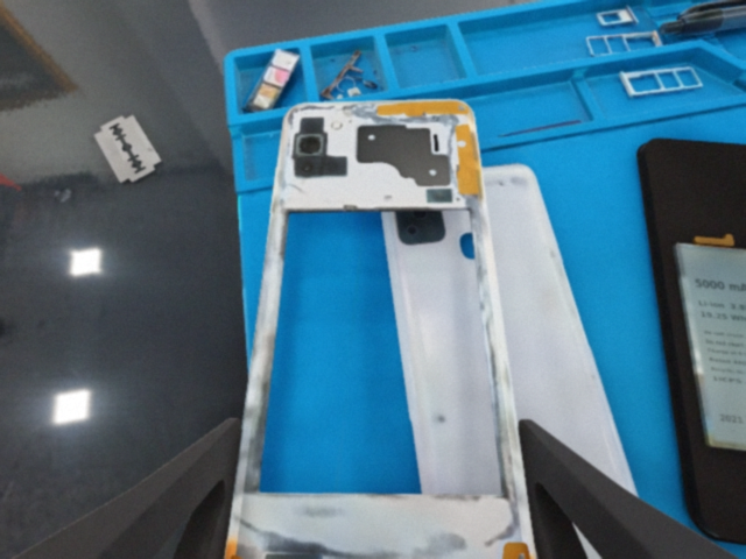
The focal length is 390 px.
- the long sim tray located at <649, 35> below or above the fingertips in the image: Above
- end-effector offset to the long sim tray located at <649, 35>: Right by 5.7 in, up by 4.6 in, forward by 6.7 in
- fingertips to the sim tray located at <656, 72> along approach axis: 5.9 in
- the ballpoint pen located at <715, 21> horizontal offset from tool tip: Right by 6.7 in
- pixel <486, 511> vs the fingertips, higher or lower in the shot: Lower
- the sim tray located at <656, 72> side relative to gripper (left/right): Right
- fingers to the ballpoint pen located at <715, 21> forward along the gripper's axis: 6.4 in
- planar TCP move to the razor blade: Left by 4.6 in, up by 2.4 in
